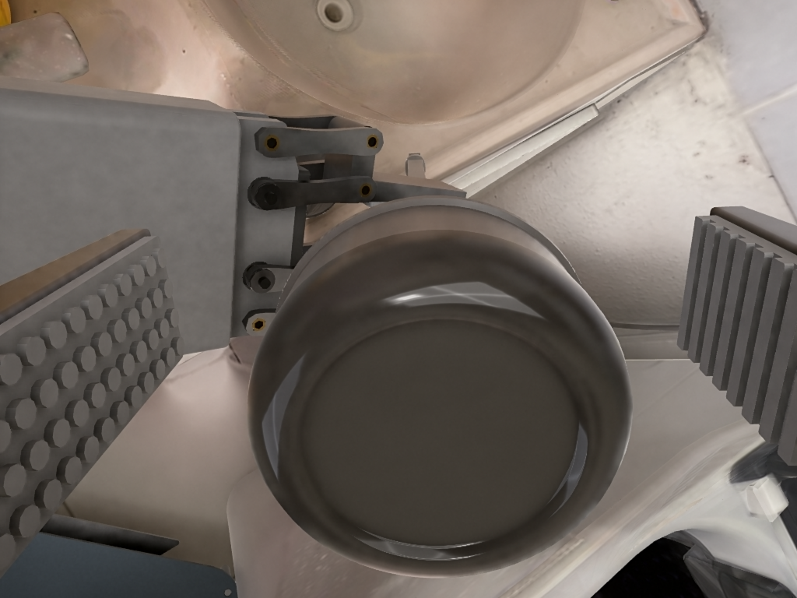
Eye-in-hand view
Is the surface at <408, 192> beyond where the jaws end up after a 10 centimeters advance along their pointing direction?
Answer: yep
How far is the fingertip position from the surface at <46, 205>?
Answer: 13.3 centimeters
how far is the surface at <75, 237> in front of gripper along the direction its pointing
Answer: 7.3 centimeters
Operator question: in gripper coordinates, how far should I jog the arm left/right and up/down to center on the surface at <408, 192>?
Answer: left by 0.6 centimeters / down by 1.9 centimeters
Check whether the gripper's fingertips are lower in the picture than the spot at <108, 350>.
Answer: nope
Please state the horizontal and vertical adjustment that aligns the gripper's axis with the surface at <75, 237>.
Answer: left by 11.0 centimeters / down by 1.6 centimeters
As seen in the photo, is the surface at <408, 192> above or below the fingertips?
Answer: above
